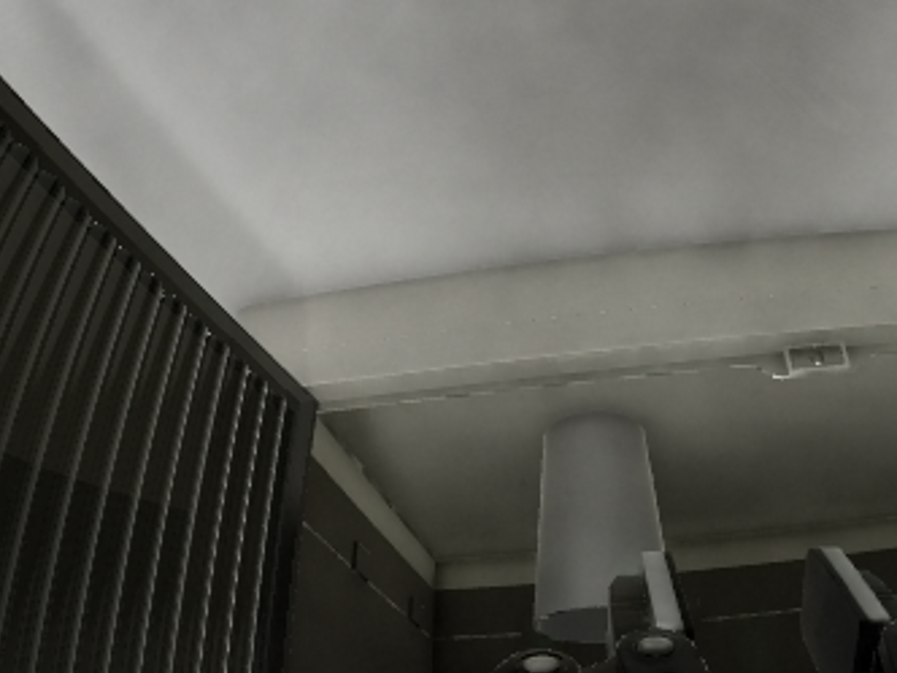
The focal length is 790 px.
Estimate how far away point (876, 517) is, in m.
0.52
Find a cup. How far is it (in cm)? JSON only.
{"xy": [582, 531], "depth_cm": 34.9}
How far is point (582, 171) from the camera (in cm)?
26.0
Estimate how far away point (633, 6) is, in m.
0.20
